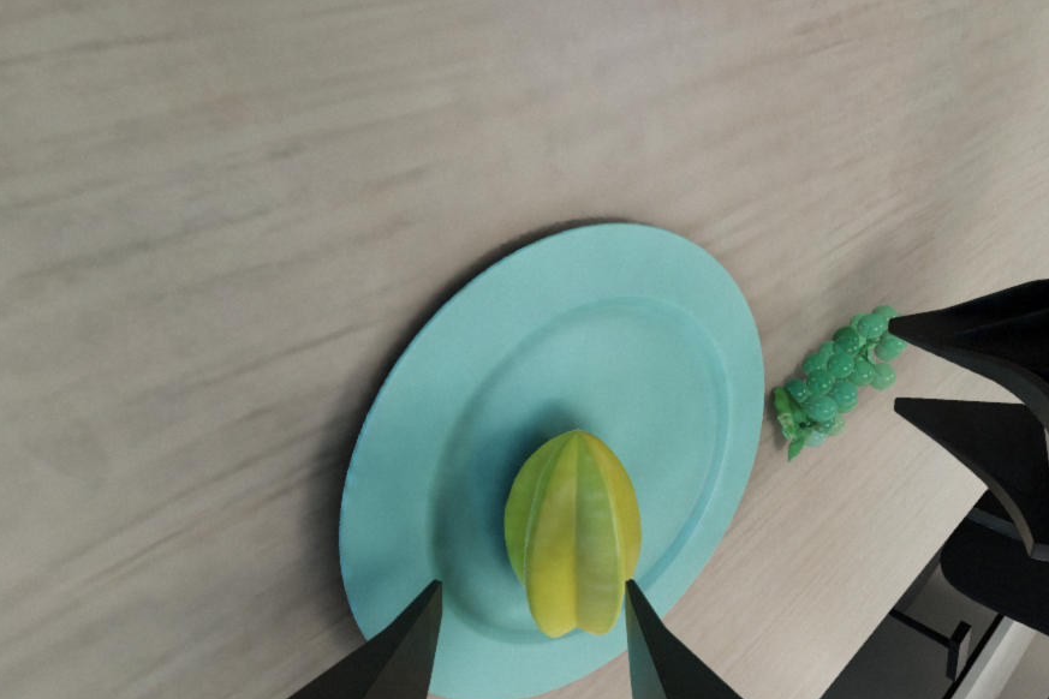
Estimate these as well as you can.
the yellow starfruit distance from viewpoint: 183 mm
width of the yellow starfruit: 61 mm
